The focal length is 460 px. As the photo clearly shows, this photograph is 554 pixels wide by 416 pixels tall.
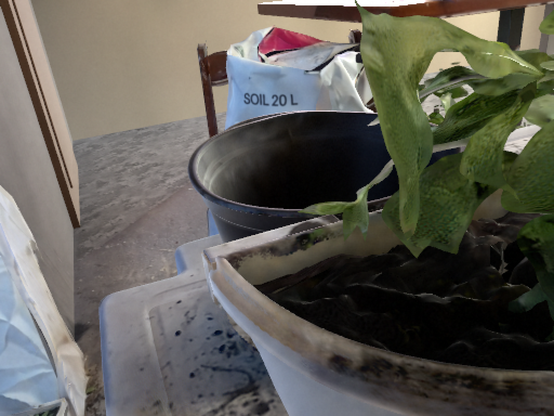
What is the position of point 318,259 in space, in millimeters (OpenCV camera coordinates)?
(15, 19, 170)

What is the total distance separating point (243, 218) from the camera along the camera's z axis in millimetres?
202

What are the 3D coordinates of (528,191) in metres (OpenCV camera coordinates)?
(0.064, -0.004, 0.117)

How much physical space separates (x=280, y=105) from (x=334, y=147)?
0.626 m

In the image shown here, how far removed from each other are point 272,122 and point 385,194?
88mm

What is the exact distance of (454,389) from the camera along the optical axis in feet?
0.343

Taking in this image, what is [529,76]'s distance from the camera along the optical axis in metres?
0.133

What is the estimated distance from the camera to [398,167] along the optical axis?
12.7 centimetres

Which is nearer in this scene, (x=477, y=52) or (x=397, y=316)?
(x=477, y=52)

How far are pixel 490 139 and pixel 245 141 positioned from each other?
0.187m

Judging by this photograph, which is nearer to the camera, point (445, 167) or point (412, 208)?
point (412, 208)

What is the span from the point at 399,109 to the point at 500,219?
3.88 inches

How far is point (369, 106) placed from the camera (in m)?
1.181

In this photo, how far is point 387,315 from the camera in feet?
0.470

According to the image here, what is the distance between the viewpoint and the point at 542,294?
0.141 meters

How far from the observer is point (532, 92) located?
4.86 inches

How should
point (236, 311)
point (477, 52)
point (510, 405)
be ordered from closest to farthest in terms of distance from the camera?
point (510, 405), point (477, 52), point (236, 311)

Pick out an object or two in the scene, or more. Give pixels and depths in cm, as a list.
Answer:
- wooden folding chair (215, 76): 118.0 cm
- green leafy plant (509, 76): 13.4 cm
